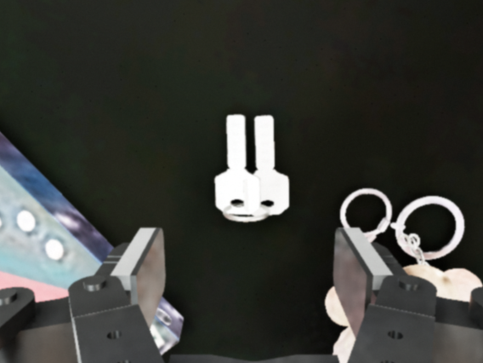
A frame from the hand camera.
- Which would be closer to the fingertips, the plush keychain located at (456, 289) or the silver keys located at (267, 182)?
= silver keys
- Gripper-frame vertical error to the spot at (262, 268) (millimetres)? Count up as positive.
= -28
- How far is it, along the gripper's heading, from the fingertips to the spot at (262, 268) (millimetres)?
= 52
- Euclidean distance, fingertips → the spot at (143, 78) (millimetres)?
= 87
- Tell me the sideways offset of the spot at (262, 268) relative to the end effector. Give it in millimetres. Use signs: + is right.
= 7
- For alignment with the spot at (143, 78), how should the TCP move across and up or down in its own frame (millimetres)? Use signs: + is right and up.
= (-43, 55)
